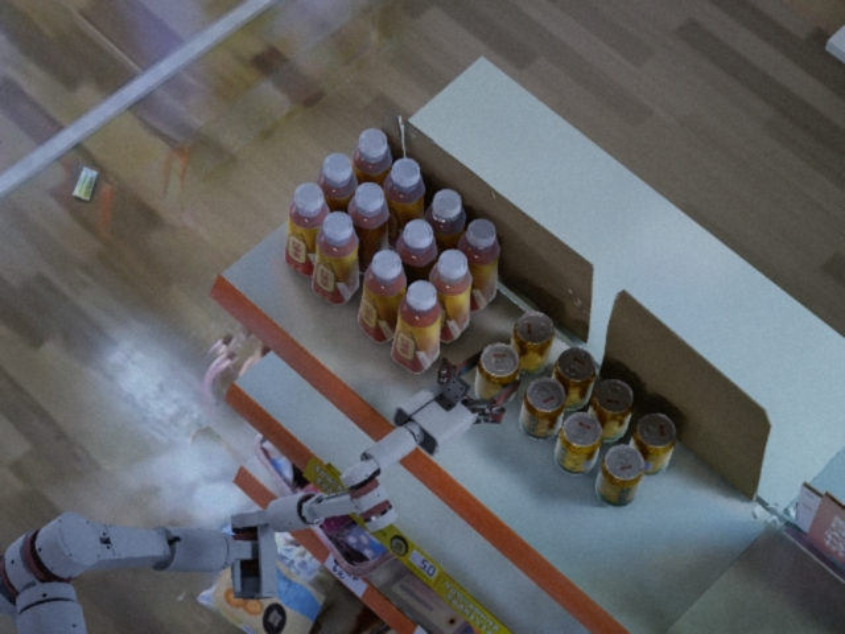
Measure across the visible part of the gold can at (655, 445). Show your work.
Real size ~ 6.4 cm
Edges: (631, 437), (671, 451)
Size in pixels = sqrt((671 - 631)**2 + (451 - 437)**2) = 42 px
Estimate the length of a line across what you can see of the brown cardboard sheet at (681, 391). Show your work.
Real size ~ 30.5 cm
Edges: (607, 328), (762, 460)
Size in pixels = sqrt((762 - 607)**2 + (460 - 328)**2) = 204 px
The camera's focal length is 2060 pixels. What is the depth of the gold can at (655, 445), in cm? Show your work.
Distance from the camera = focal length * real size / size in pixels = 2060 * 6.4 / 42 = 313.9 cm
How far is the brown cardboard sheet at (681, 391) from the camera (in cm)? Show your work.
Distance from the camera = focal length * real size / size in pixels = 2060 * 30.5 / 204 = 308.0 cm
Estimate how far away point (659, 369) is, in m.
3.072
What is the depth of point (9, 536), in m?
4.443
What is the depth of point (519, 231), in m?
3.112
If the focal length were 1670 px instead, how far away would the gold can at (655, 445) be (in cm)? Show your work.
Distance from the camera = focal length * real size / size in pixels = 1670 * 6.4 / 42 = 254.5 cm
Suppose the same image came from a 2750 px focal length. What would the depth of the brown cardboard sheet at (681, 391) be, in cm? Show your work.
Distance from the camera = focal length * real size / size in pixels = 2750 * 30.5 / 204 = 411.2 cm
